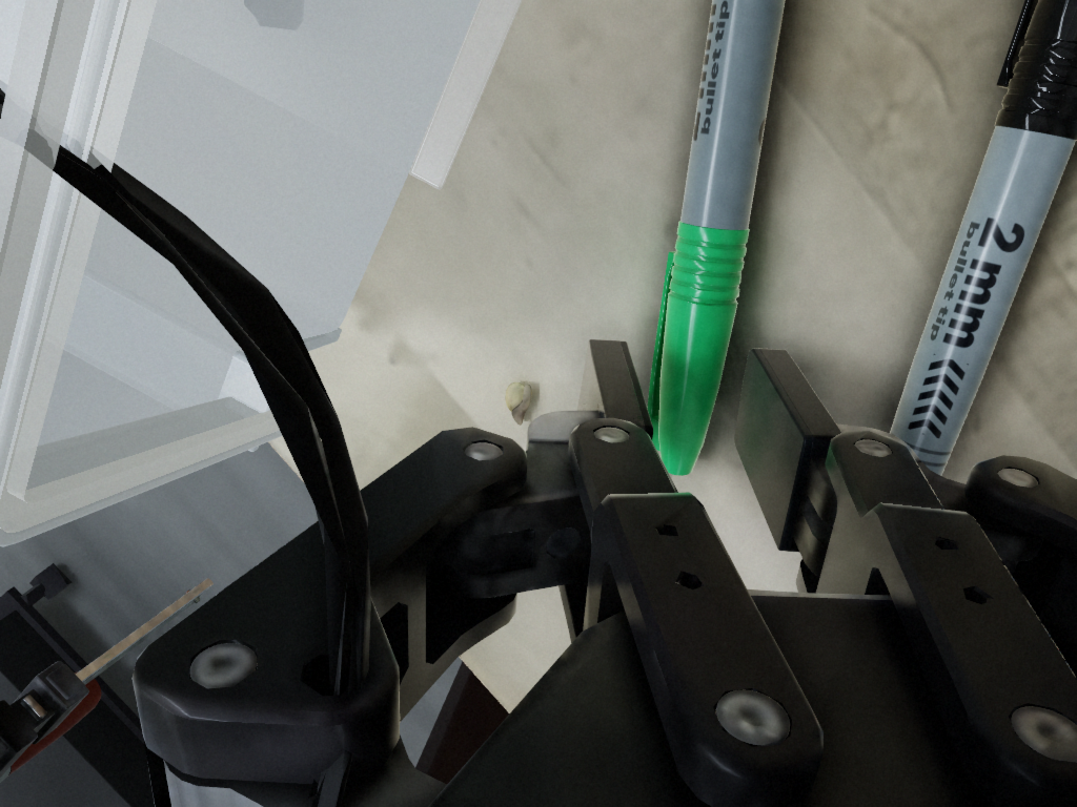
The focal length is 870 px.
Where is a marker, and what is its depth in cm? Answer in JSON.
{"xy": [725, 78], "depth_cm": 15.0}
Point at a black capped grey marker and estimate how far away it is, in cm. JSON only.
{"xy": [1040, 161], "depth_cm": 14.4}
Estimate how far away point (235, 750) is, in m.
0.076
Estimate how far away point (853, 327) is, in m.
0.171
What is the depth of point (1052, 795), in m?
0.069
